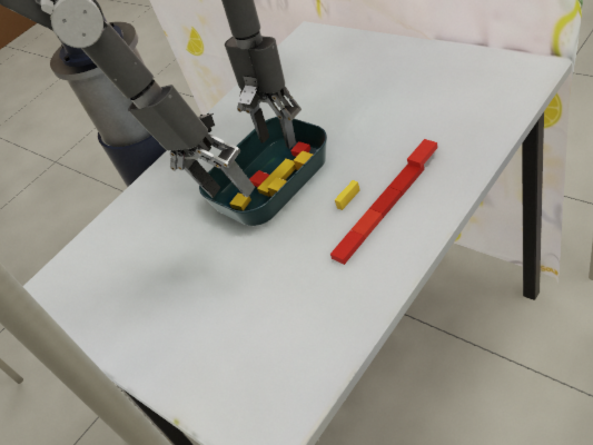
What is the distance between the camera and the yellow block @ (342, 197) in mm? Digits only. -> 1103
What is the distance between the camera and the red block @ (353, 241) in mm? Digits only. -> 1038
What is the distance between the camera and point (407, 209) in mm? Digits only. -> 1074
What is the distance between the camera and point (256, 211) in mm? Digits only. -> 1098
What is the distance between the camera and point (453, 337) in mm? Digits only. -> 1723
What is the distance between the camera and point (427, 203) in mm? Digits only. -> 1073
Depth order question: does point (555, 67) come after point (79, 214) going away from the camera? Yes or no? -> No.
